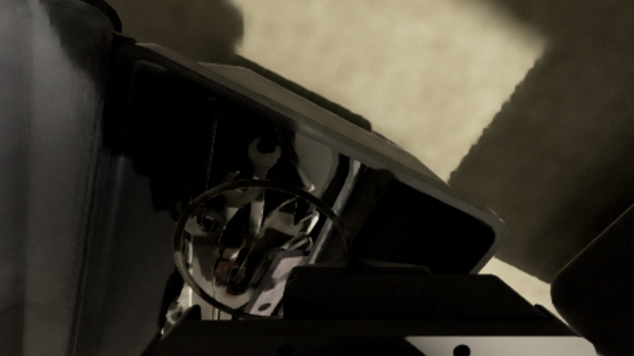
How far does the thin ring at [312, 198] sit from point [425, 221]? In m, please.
around 0.080 meters
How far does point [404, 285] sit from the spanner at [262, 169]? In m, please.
around 0.154 meters
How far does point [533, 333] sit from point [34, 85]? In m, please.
around 0.221 meters
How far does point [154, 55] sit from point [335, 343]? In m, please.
around 0.112 meters
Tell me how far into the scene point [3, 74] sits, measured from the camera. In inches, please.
around 5.5 inches
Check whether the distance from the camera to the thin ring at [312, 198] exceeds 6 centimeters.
yes
